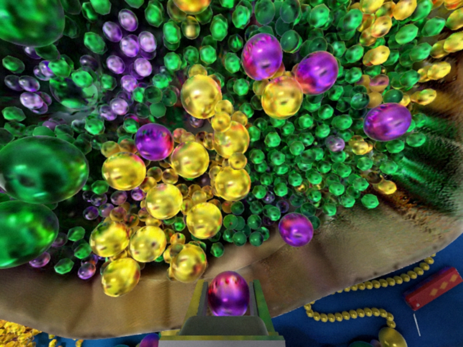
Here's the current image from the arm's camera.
left or right from the jaws to the gold bead at pixel [158, 200]: left
gripper approach distance the gold bead at pixel [158, 200]: 1.8 centimeters
